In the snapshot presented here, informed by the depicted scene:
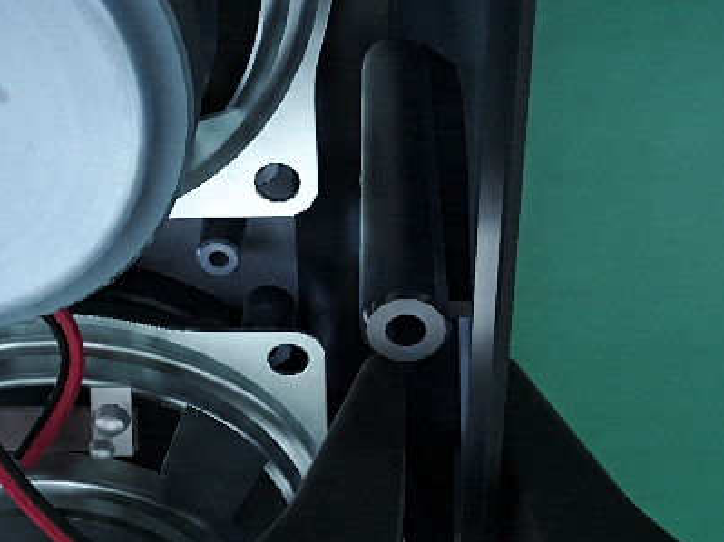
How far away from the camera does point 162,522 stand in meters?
0.143

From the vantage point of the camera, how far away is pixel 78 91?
0.093m

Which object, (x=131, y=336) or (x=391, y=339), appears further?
(x=131, y=336)

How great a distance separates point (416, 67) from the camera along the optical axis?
110 millimetres

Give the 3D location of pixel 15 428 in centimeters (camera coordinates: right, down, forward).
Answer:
(-3.8, 1.7, 14.0)

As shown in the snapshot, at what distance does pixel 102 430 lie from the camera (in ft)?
0.452

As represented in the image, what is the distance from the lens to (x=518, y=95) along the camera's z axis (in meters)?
0.073

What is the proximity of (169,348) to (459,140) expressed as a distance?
5.6 centimetres

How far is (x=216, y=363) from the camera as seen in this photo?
0.490 ft

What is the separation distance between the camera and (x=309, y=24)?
12.3 cm

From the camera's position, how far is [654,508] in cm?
22.0

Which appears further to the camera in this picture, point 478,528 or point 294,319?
point 294,319

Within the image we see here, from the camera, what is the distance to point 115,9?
0.090 m

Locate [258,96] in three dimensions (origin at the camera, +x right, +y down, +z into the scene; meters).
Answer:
(-0.010, -0.017, 0.126)

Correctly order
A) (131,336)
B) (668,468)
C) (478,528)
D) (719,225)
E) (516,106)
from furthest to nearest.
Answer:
(668,468) → (719,225) → (131,336) → (478,528) → (516,106)

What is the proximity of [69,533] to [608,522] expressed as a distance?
63mm

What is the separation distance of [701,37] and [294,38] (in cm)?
6.9

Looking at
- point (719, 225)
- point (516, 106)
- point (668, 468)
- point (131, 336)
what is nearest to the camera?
point (516, 106)

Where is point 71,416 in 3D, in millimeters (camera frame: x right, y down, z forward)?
(-32, 16, 140)

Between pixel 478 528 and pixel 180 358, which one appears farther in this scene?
pixel 180 358

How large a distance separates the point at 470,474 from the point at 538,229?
0.321 feet
